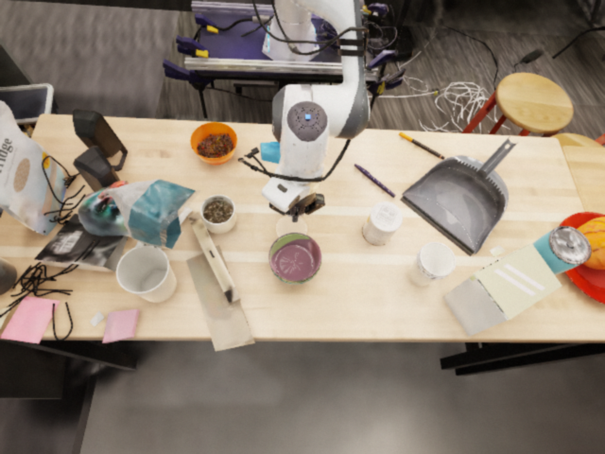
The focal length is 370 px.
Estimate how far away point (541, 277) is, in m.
0.751
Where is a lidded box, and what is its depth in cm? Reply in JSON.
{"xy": [508, 296], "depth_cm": 72.9}
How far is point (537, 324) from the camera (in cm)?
87.5
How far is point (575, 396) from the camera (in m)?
1.722
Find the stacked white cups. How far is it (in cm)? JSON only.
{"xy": [425, 265], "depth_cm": 88.9}
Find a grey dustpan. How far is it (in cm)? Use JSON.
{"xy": [467, 216], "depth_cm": 97.6}
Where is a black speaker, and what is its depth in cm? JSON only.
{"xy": [93, 122], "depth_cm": 82.6}
